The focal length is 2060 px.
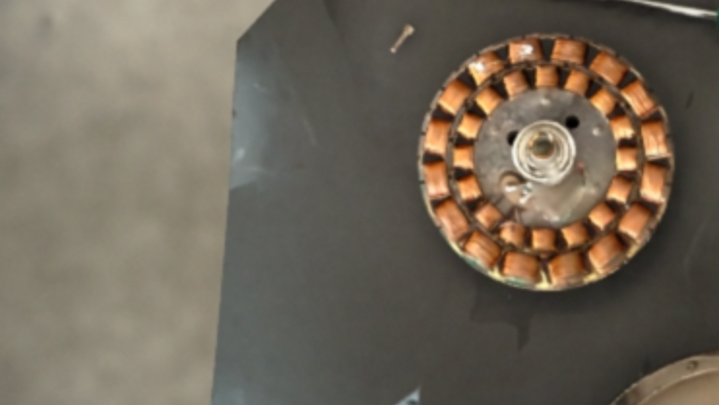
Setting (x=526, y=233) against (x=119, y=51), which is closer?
(x=526, y=233)

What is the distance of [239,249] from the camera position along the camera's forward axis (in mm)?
1223

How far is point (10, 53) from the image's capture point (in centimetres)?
201.2

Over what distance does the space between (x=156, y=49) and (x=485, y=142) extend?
875 millimetres

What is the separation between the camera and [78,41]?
2005mm

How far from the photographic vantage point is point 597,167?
1160mm

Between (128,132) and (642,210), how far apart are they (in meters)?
0.925

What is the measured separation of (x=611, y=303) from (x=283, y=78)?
0.236 metres

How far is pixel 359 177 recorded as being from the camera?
47.97 inches

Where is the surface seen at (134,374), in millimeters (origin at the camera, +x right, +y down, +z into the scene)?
(-212, 163, 1965)

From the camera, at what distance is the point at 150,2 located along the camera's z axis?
6.562 ft

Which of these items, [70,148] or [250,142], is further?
[70,148]

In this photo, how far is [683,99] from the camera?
47.25 inches

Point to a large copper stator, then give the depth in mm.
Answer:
[543, 219], 1161 mm

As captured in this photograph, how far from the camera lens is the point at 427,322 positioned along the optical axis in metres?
1.205

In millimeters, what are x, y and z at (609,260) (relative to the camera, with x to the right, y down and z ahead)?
(141, 33, 1153)

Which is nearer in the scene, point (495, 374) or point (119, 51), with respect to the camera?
point (495, 374)

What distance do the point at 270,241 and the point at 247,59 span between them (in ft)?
0.361
